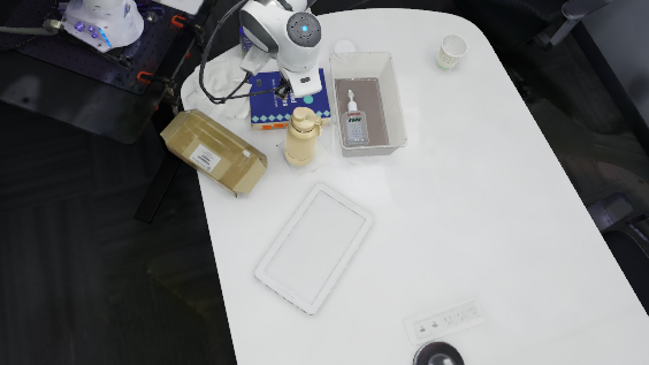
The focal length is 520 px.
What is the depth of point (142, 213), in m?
2.09
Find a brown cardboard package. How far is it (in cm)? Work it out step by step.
Location: (222, 161)
Opposite edges: (172, 121), (257, 181)
Span in the image = sqrt((257 - 172)**2 + (181 - 121)**2) = 104 px
True span ~ 31.2 cm
Depth = focal length * true span / span in the image = 520 * 31.2 / 104 = 156.0 cm
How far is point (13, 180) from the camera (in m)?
2.17
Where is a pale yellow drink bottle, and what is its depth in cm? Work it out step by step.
Location: (296, 139)
Opposite edges: (286, 138), (316, 142)
Span in the image = sqrt((316 - 286)**2 + (142 - 138)**2) = 30 px
True span ~ 8.3 cm
Depth = focal length * true span / span in the image = 520 * 8.3 / 30 = 143.9 cm
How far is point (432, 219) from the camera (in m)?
1.55
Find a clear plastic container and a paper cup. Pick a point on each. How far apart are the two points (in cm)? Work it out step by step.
Clear plastic container: at (361, 67), depth ~ 169.1 cm
Paper cup: at (452, 53), depth ~ 178.1 cm
Gap in the image plane ~ 31.9 cm
Depth gap = 178.1 - 169.1 = 9.0 cm
Total distance = sqrt(gap in the image plane**2 + depth gap**2) = sqrt(31.9**2 + 9.0**2) = 33.1 cm
